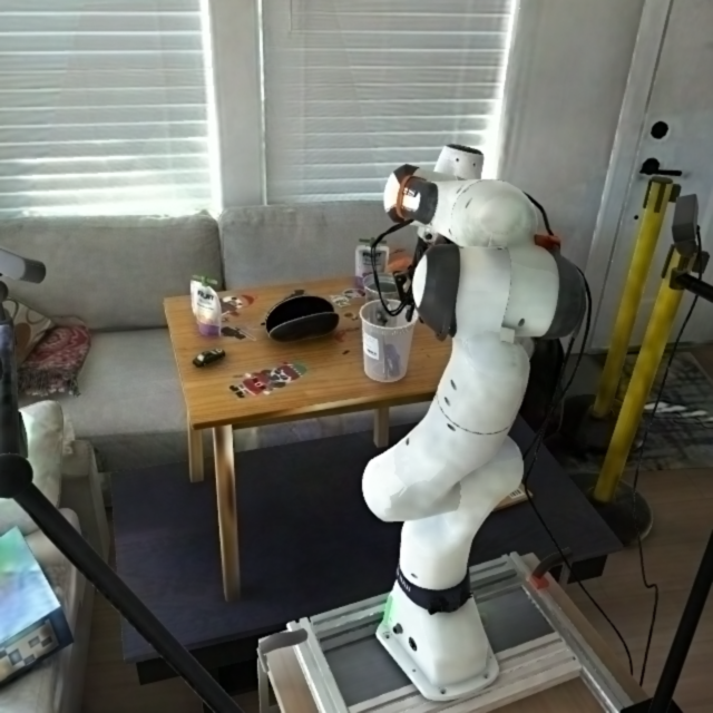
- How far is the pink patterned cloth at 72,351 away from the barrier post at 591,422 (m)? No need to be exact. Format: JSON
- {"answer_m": 1.9}
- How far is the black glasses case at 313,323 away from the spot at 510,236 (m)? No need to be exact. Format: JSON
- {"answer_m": 0.7}
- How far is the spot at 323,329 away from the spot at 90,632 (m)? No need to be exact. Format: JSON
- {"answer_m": 1.2}
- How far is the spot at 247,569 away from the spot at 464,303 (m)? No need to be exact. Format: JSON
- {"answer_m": 1.1}
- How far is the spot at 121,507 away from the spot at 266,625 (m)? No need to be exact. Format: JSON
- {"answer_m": 0.5}
